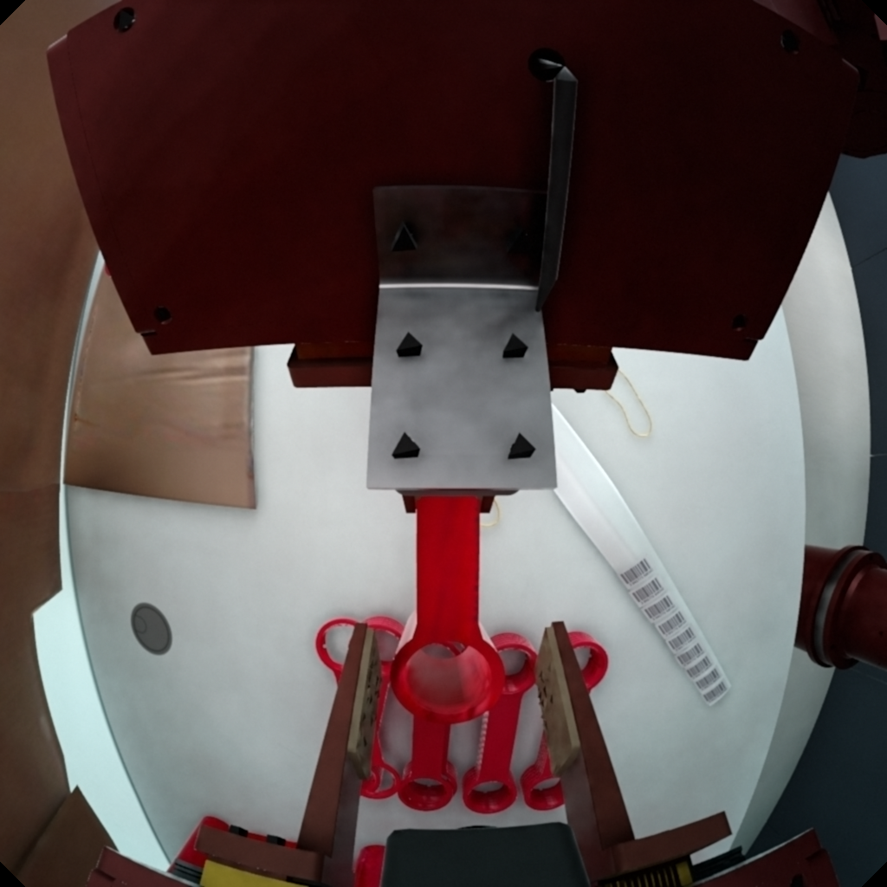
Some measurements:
Quick one: is the white barcode label strip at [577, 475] leftward of the tool tip? Yes or no?
No

Which is closer, the surface at [201, 419] or the flat red bar @ [433, 734], to the gripper fingertips?
flat red bar @ [433, 734]

What forward distance along the gripper's pointing direction separates the fingertips from the surface at [14, 364]? In inches, please.
4.5

Operator question: how far should I jog the arm left/right and up/down to center on the surface at [14, 364]? In inches, please.
left 12.3, up 3.0

Should the hand be moved left or right to match up with the surface at [48, 480]?
left

